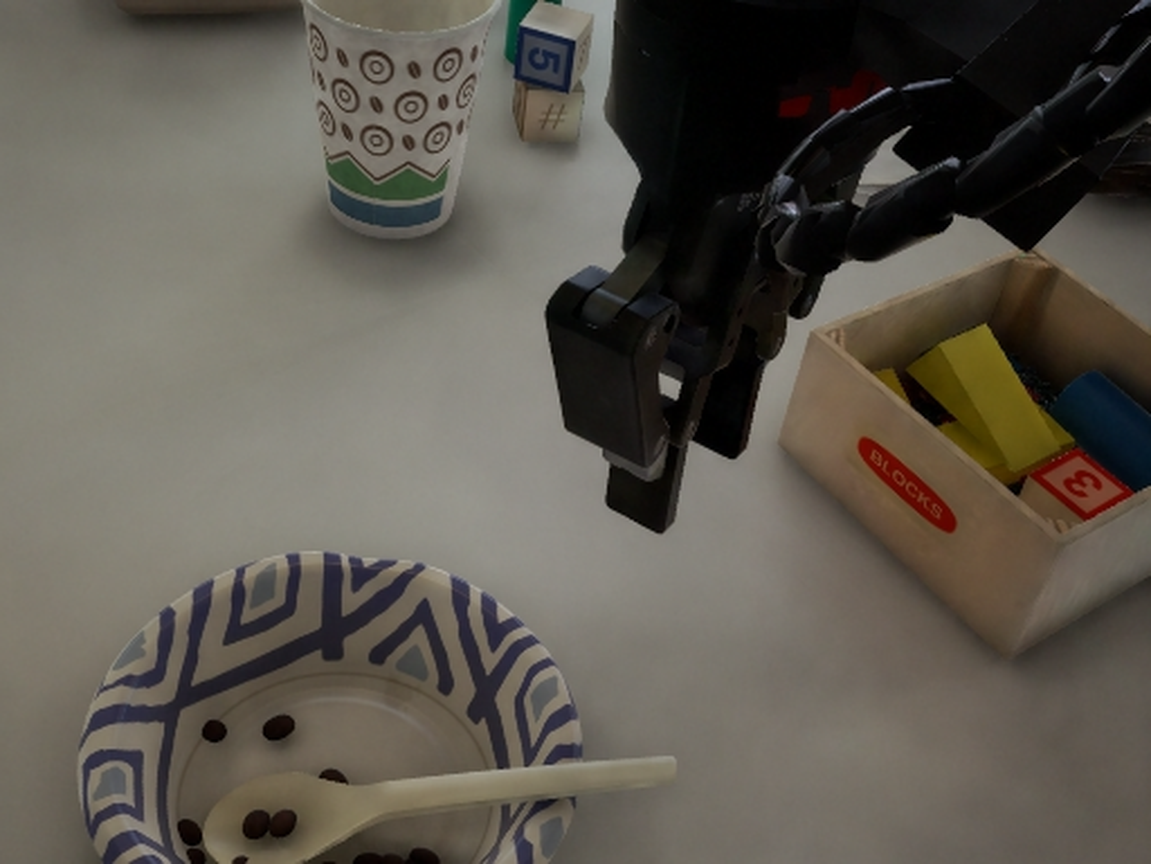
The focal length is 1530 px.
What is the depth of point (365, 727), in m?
0.51
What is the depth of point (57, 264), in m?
0.67
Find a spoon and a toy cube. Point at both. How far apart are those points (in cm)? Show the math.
Spoon: pixel (324, 829), depth ≈ 47.2 cm
Toy cube: pixel (563, 59), depth ≈ 75.4 cm
Difference in the image plane ≈ 31.3 cm
Depth difference = 75.4 - 47.2 = 28.2 cm
Straight-line distance = √(difference in the image plane² + depth difference²) = √(31.3² + 28.2²) = 42.1 cm
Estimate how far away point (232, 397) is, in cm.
62.4
